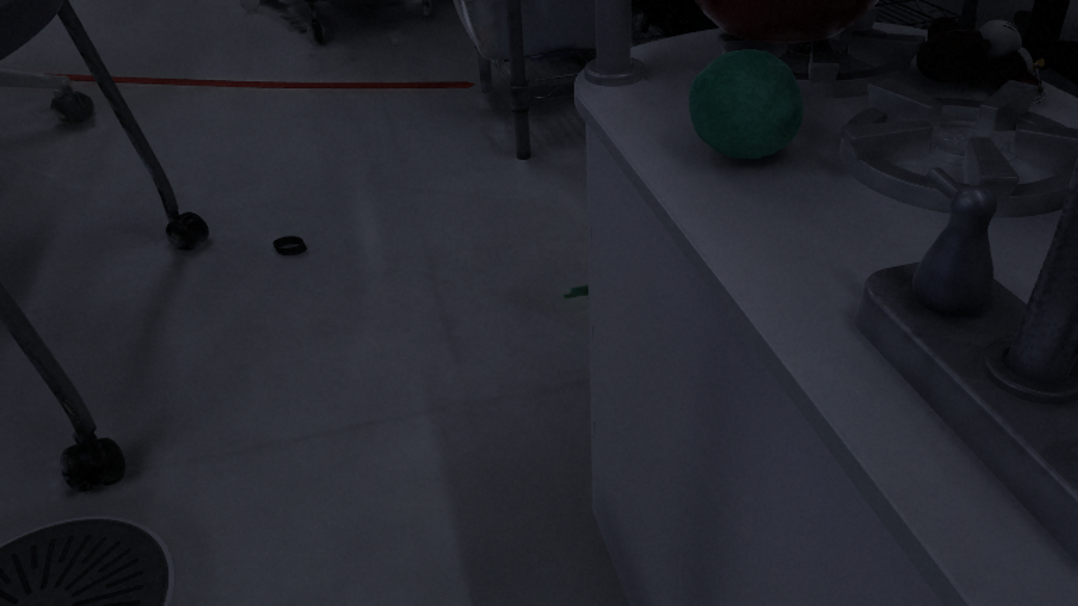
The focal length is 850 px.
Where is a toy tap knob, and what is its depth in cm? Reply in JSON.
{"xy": [957, 253], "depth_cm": 32.7}
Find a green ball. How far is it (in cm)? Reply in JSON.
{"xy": [730, 115], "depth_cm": 46.8}
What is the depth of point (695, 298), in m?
0.46
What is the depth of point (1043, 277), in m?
0.28
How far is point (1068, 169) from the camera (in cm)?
44.8
